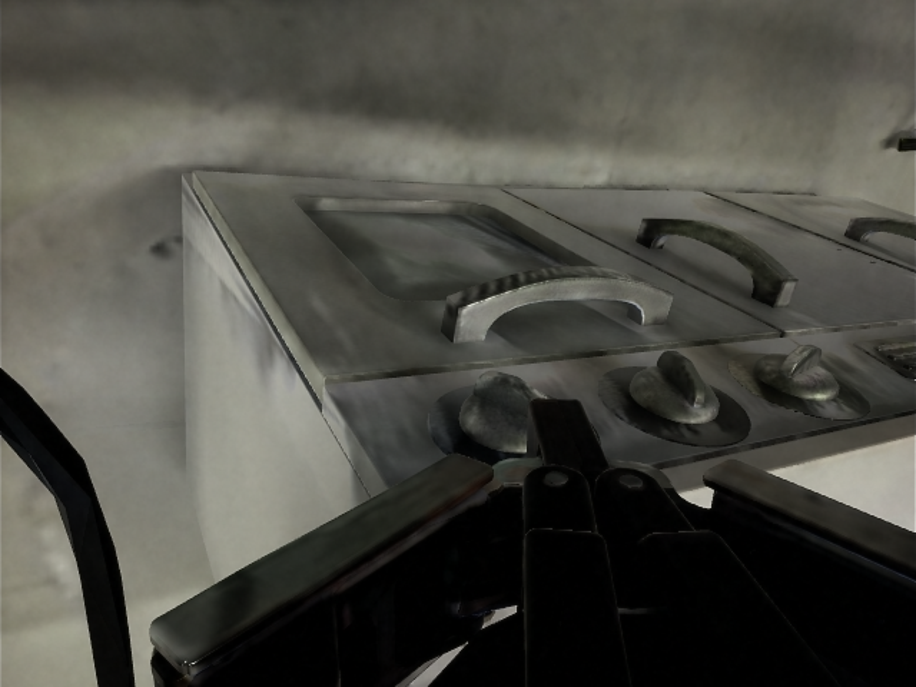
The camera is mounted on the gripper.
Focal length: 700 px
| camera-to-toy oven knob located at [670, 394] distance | 26.5 cm. |
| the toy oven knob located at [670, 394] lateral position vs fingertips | Right by 6.0 cm. |
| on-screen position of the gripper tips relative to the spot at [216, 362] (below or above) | Below. |
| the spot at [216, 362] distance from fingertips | 32.9 cm. |
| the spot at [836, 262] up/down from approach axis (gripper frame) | Down by 3.7 cm. |
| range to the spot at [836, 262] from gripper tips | 44.9 cm. |
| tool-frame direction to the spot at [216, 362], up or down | Down. |
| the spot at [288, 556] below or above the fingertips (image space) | Below. |
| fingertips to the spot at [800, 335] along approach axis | 20.0 cm. |
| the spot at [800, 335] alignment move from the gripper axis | Right by 16.7 cm, down by 4.2 cm. |
